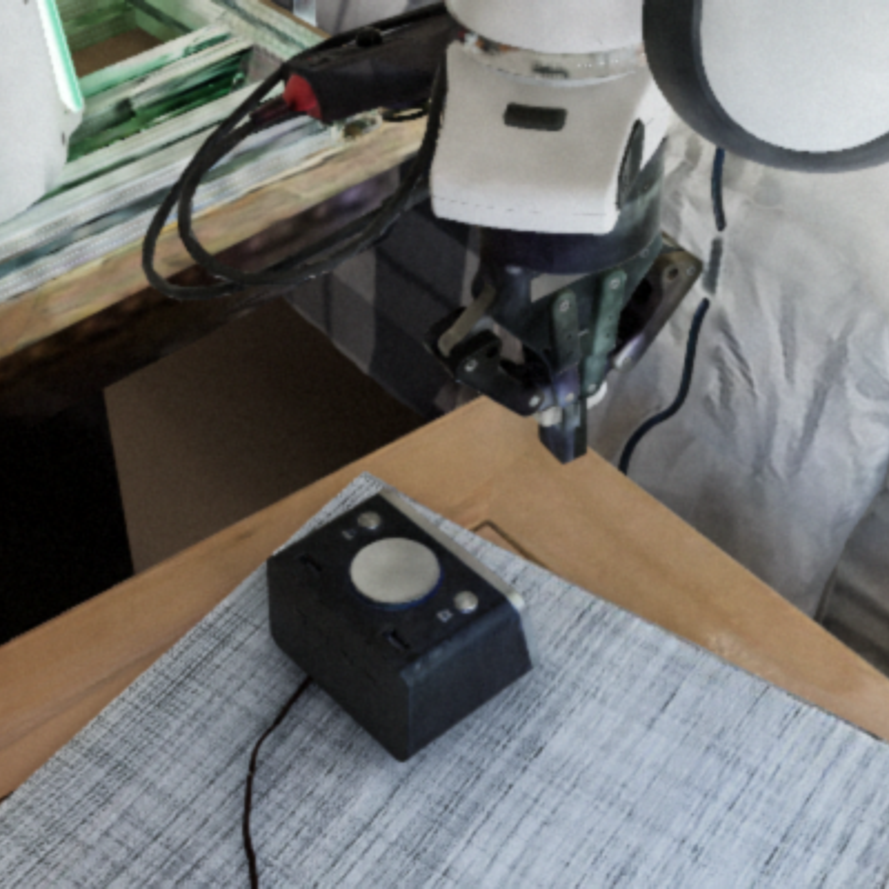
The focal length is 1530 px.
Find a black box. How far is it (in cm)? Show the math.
Location: (421, 641)
Edges: (307, 533), (486, 704)
Apparent span = sqrt((486 - 307)^2 + (704 - 533)^2) = 248 px
Physical span ≈ 11.1 cm
Distance from the camera = focal length * physical span / apparent span = 1530 * 11.1 / 248 = 68.5 cm
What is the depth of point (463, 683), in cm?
66.6
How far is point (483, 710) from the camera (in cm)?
70.4
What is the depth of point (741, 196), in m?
1.000
